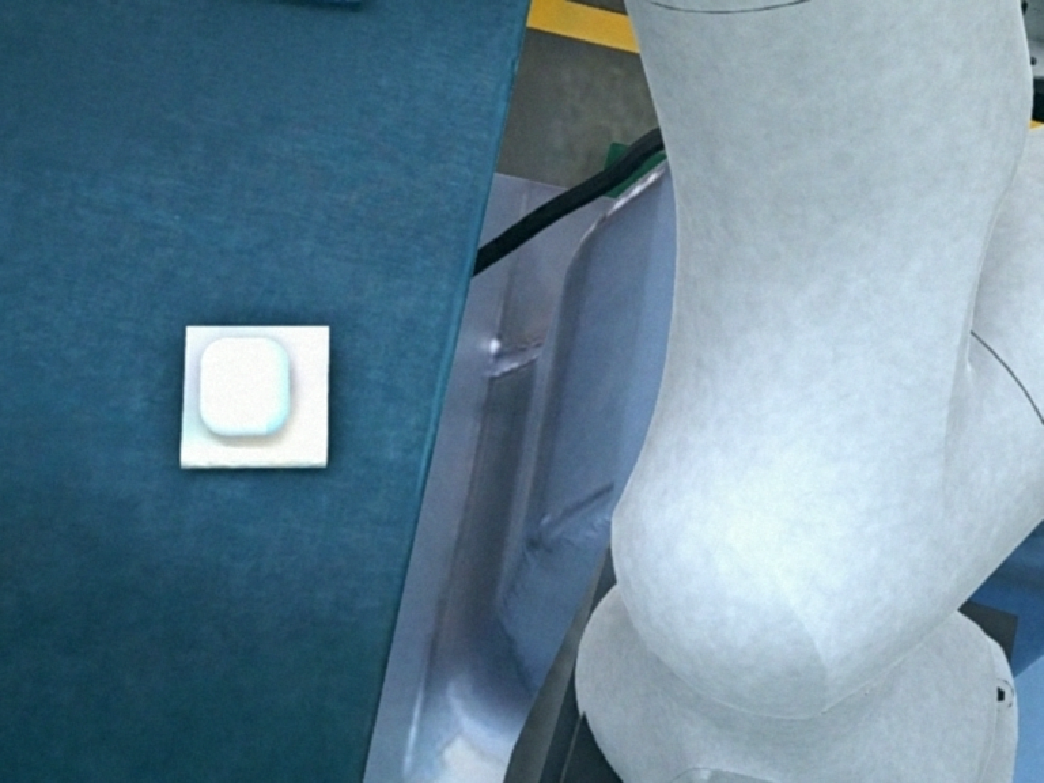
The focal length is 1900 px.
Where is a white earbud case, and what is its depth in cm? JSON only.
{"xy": [237, 403], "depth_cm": 97.4}
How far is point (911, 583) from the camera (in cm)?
58.7
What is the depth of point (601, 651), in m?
0.920
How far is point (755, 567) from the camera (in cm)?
57.2
